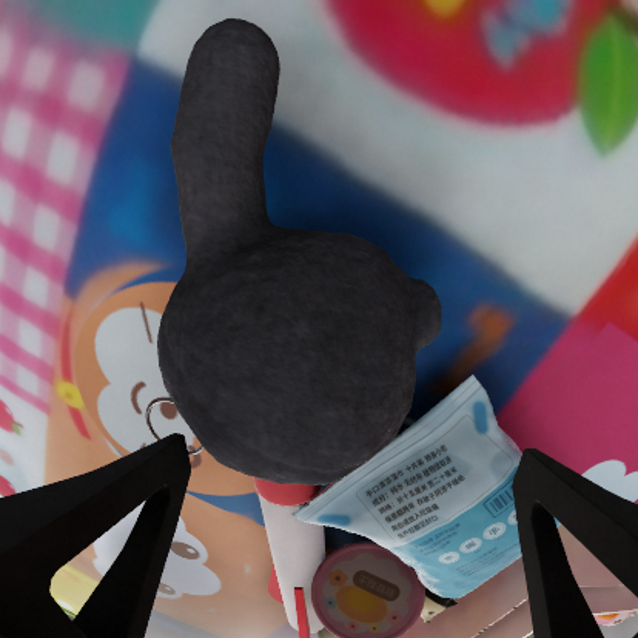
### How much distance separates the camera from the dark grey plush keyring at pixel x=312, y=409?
103 mm

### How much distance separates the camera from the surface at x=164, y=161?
141 mm

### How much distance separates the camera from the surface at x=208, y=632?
310 mm

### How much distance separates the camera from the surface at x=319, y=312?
101 mm

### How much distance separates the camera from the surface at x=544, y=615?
73 mm

